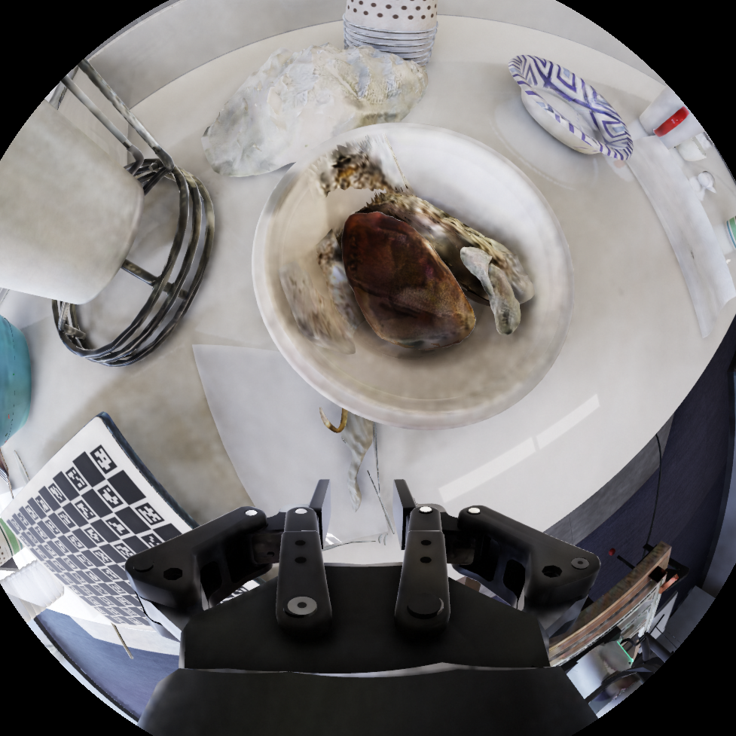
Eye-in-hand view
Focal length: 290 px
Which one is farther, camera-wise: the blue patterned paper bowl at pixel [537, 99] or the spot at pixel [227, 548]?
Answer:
The blue patterned paper bowl at pixel [537, 99].
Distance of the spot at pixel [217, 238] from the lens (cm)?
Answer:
16.6cm.
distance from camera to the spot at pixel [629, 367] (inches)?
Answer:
6.9in.
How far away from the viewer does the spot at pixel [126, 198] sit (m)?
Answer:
0.104m.
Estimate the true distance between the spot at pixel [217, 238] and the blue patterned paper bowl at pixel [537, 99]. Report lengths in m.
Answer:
0.283m.
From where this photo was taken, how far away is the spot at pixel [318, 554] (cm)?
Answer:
6.6cm.
